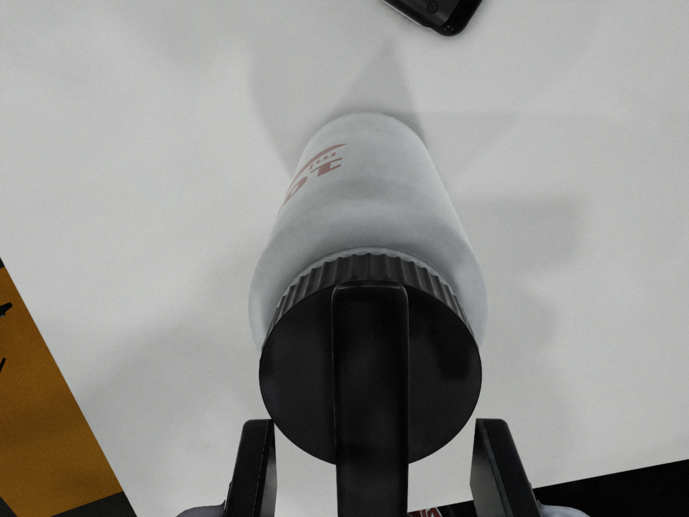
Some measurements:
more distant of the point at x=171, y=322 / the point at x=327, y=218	The point at x=171, y=322
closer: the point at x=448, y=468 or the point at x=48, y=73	The point at x=48, y=73
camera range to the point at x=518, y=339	44.9 cm
